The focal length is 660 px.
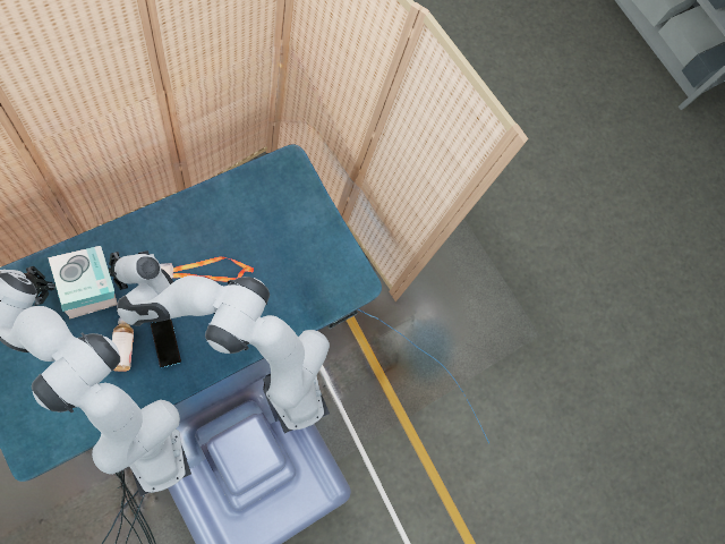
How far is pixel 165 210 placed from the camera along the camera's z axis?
247.6 centimetres

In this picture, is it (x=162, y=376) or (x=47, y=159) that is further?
(x=47, y=159)

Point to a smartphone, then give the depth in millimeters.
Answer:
[167,350], 2308 millimeters

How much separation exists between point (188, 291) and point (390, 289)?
1.618m

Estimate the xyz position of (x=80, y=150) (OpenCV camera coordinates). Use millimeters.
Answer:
(-1058, -458, 2495)

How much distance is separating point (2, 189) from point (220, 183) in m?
0.787

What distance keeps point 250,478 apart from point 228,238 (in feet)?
2.846

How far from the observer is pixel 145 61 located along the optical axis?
2.240 meters

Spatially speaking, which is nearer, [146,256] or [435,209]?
[146,256]

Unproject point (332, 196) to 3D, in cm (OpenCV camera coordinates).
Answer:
(-14.5, -36.5, 321.7)

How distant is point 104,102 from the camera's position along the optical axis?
7.607 feet

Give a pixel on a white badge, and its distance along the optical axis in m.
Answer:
(168, 268), 2.402 m

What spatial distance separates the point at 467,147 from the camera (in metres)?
2.066

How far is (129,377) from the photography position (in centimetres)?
226.8

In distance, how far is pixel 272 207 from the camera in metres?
2.552

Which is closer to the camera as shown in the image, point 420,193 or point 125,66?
point 125,66

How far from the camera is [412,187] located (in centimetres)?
251.8

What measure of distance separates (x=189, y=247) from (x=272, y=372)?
2.405 ft

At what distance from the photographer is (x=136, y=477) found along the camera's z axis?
2158mm
